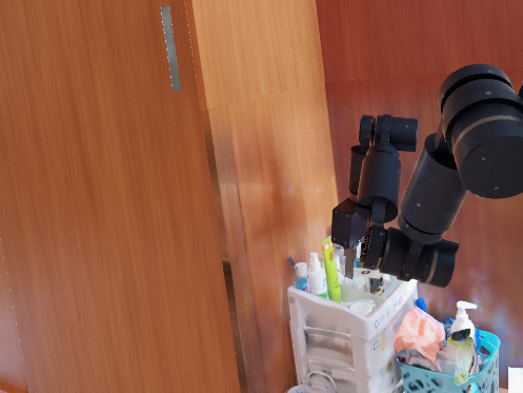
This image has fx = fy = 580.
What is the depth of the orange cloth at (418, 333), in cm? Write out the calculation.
True size ~ 9.1 cm
Endpoints: (401, 326), (438, 342)
Size in pixels = sqrt((438 - 401)**2 + (342 - 326)**2) = 40 px
Distance = focal length * true size / size in pixels = 580 * 9.1 / 40 = 131.9 cm
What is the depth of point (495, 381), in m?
1.240
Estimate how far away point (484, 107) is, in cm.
66.4
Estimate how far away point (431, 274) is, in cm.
89.9
